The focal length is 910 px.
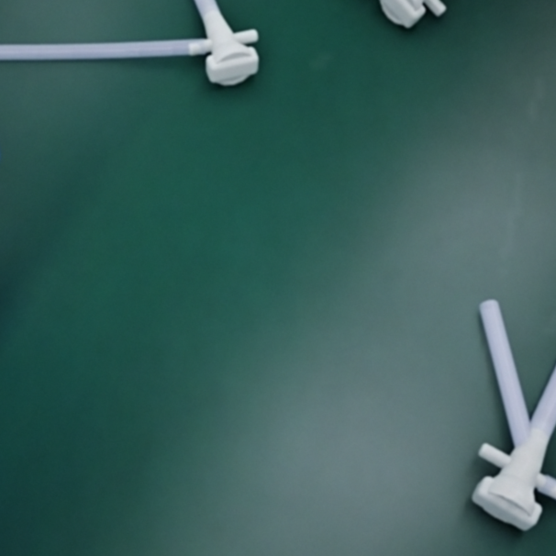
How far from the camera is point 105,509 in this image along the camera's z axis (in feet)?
0.628

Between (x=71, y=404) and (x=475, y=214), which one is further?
(x=475, y=214)

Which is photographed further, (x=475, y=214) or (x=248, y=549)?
(x=475, y=214)

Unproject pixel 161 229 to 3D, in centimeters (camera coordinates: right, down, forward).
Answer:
(-2.9, -1.2, 22.5)

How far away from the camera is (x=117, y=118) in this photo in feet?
0.784

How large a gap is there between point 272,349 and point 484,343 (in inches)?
1.99

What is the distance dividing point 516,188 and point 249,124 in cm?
7.1

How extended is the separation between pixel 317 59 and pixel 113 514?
13.6 centimetres

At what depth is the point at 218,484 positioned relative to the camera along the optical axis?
19.6 cm

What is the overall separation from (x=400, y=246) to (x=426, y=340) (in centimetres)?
2.6

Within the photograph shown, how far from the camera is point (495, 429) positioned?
20.9cm

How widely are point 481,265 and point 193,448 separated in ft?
0.279

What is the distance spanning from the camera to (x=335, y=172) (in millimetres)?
238

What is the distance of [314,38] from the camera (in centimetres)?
25.8

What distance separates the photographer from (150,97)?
0.798ft

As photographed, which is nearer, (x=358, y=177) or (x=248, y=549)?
(x=248, y=549)

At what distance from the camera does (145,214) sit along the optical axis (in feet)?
0.743

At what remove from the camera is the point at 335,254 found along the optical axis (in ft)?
0.742

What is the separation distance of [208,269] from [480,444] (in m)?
0.075

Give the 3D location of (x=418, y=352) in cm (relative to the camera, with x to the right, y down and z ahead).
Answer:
(3.3, 1.8, 21.6)

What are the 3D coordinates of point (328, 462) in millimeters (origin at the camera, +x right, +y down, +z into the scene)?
(11, 41, 201)
